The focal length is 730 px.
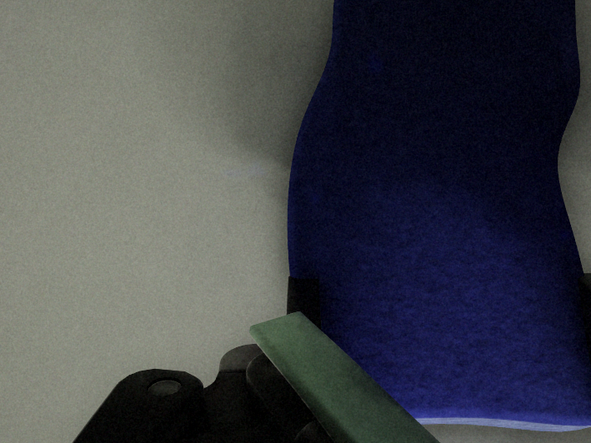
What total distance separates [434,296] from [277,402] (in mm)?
59

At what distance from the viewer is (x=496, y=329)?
0.152 metres

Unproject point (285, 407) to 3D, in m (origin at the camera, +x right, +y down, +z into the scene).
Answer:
(-0.001, 0.027, 0.106)

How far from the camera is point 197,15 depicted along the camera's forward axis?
21.5 cm

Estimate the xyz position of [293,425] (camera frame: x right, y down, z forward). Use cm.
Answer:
(0.0, 2.8, 10.1)

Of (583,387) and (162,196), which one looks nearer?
(583,387)

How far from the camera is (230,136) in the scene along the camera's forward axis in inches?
7.89

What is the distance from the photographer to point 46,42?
0.698 ft

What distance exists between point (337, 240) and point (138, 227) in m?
0.059

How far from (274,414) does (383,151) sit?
0.079 meters

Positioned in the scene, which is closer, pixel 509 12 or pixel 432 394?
pixel 432 394

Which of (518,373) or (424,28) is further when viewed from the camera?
(424,28)

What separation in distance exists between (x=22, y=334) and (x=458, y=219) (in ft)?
0.360

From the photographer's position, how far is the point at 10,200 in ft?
0.639

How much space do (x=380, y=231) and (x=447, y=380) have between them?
0.035m

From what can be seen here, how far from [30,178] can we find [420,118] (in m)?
0.105

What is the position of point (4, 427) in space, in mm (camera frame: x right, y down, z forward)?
(-69, 49, 174)

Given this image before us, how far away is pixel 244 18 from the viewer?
0.703ft

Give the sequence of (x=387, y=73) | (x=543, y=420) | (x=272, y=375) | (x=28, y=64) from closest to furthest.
(x=272, y=375), (x=543, y=420), (x=387, y=73), (x=28, y=64)

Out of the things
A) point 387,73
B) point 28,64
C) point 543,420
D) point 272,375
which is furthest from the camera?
point 28,64

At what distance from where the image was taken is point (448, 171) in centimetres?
16.5

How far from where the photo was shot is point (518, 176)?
165 millimetres

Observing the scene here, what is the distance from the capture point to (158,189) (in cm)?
19.5
